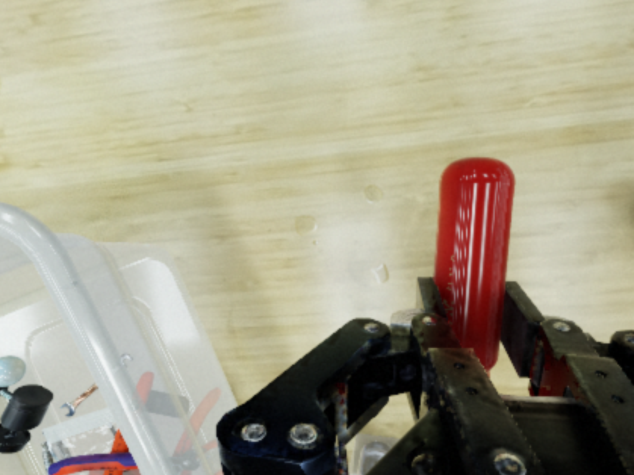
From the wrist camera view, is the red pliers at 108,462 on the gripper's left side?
yep

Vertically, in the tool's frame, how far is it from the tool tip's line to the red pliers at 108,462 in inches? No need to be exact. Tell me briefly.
7 inches down.

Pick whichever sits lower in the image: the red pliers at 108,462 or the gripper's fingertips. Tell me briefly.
In the image, the red pliers at 108,462 appears lower than the gripper's fingertips.

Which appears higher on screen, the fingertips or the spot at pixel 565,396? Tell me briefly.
The fingertips are higher in the picture.

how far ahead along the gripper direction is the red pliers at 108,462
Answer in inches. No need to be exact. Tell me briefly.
The red pliers at 108,462: 3 inches.

